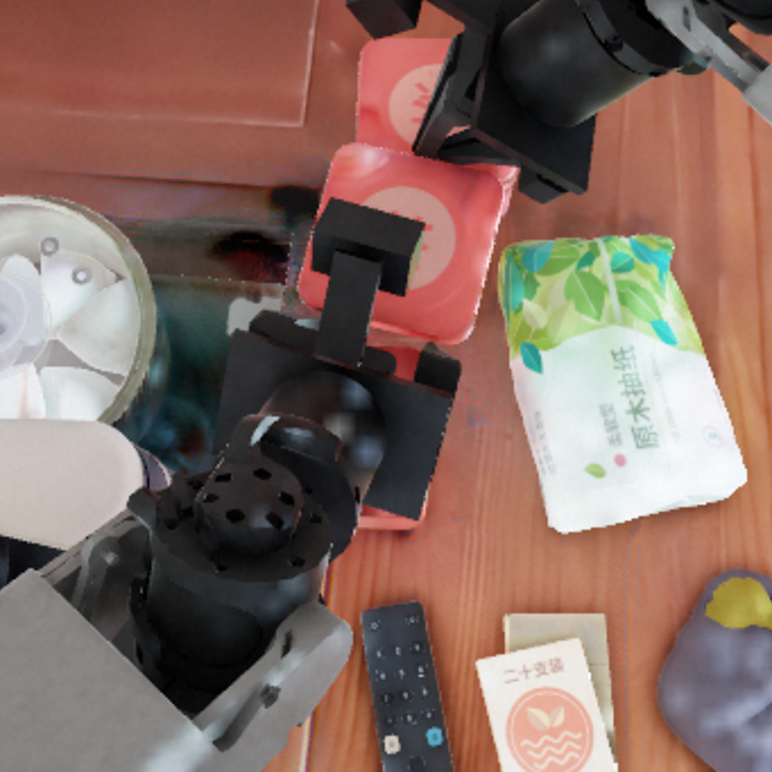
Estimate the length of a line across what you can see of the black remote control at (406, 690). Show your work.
Actual size ≈ 3.7 cm
Opposite edges: (371, 696), (438, 685)
Size in pixels = √((438 − 371)² + (696 − 685)²) = 68 px
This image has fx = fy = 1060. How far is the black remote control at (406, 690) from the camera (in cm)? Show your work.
Depth = focal length × actual size / size in pixels = 1060 × 3.7 / 68 = 57.7 cm
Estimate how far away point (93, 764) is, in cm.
29.6
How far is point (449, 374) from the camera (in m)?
0.484
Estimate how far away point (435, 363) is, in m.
0.484
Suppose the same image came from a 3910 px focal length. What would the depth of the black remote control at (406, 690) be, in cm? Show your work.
Depth = focal length × actual size / size in pixels = 3910 × 3.7 / 68 = 212.8 cm
